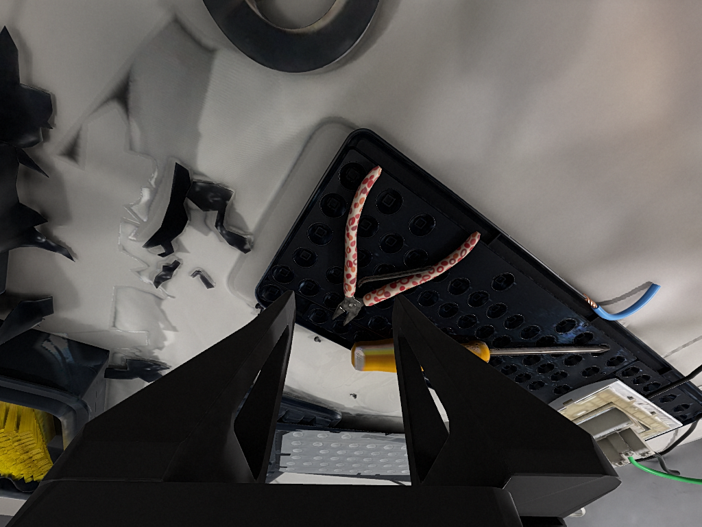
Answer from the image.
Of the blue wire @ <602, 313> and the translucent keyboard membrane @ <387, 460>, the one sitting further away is the translucent keyboard membrane.
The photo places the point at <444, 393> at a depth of 2.5 inches.
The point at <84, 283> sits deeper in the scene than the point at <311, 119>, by 2.3 inches.
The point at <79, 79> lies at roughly 4.8 inches from the camera.
